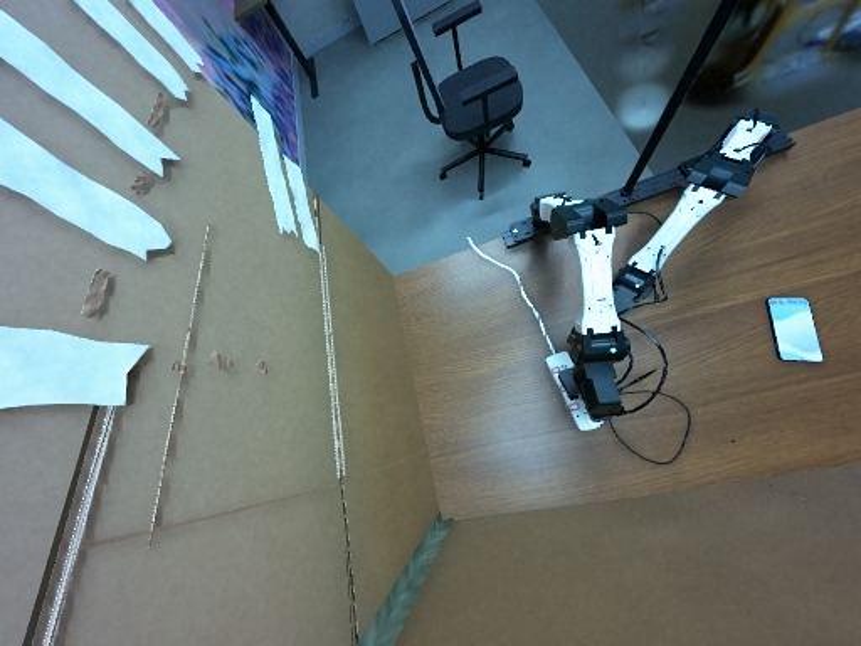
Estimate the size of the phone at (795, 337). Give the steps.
Actual size ≈ 15.6 cm
Opposite edges: (786, 298), (801, 361)
Size in pixels = sqrt((801 - 786)^2 + (361 - 298)^2) = 65 px
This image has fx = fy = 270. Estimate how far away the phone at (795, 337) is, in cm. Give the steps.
Depth = focal length * actual size / size in pixels = 270 * 15.6 / 65 = 64.8 cm
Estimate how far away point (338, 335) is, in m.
0.533
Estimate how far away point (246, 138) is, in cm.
44.5
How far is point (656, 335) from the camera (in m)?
0.724
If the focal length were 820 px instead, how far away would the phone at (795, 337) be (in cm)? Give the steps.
Depth = focal length * actual size / size in pixels = 820 * 15.6 / 65 = 196.8 cm
